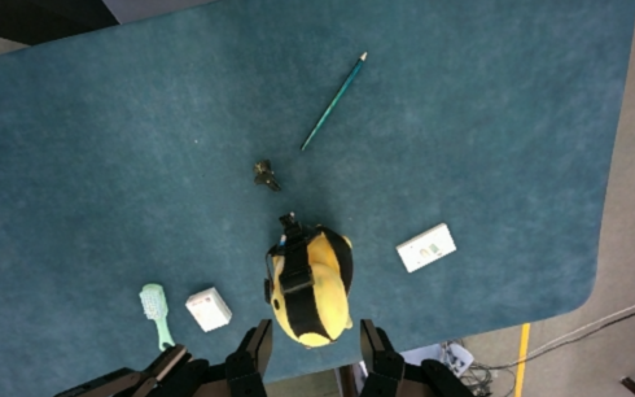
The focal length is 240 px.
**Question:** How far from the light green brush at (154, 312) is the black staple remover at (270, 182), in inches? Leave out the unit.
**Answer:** 13.3

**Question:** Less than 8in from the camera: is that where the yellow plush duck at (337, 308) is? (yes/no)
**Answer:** no

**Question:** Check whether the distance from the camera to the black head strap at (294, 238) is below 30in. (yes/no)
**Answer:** yes

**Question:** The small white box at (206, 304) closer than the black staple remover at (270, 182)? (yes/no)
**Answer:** no

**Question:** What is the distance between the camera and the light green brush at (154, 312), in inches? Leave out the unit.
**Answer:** 18.0

